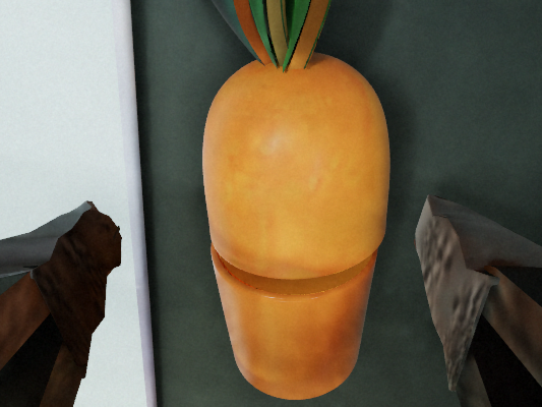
From the camera, how far is the orange toy carrot seen at (276, 130)? Round it.
The distance between the lens and the orange toy carrot seen at (276, 130) is 7 cm.
Out of the point at (379, 77) and the point at (363, 193), which is closer in?
In the comparison between the point at (379, 77) and the point at (363, 193), the closer to the camera is the point at (363, 193).
whats closer to the camera the point at (273, 388) or the point at (238, 157)
Between the point at (238, 157) and the point at (273, 388), the nearer to the camera turns out to be the point at (238, 157).
How much distance separates the camera from the point at (410, 110)? Round it.
The point at (410, 110) appears at a camera distance of 10 cm.
Would you say the point at (526, 75) sits under 20 cm away from the camera?
Yep.
